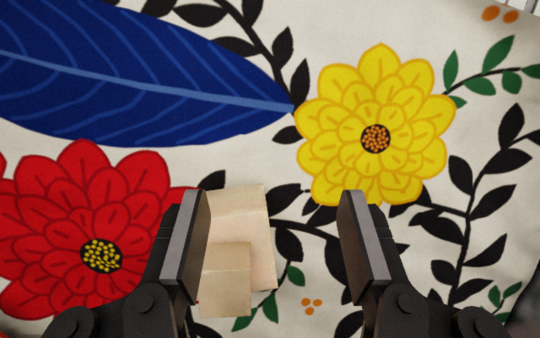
depth to the spot at (207, 152): 0.22 m
depth to the spot at (445, 274): 0.27 m
depth to the spot at (366, 209): 0.10 m
depth to the spot at (487, 258): 0.26 m
depth to the spot at (127, 335): 0.07 m
depth to the spot at (186, 156): 0.22 m
the spot at (57, 229) depth value: 0.23 m
the spot at (445, 274) → the spot at (207, 152) length: 0.25 m
